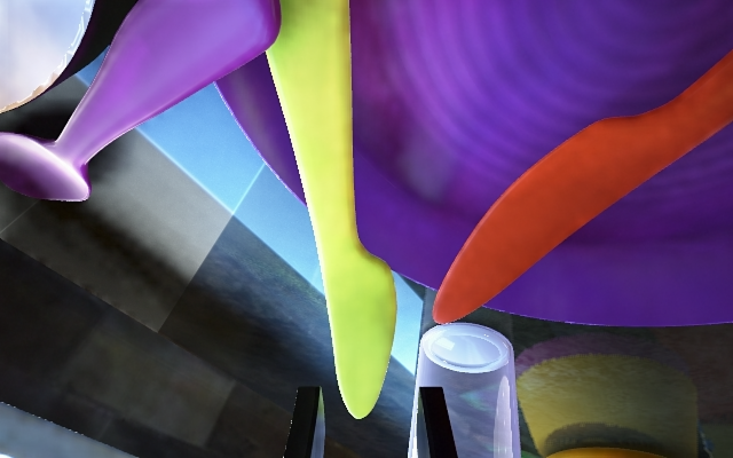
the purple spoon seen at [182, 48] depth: 0.076 metres
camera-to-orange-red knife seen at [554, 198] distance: 0.094 metres
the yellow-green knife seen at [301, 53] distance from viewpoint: 0.083 metres
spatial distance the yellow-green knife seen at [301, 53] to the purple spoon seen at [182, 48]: 0.023 metres
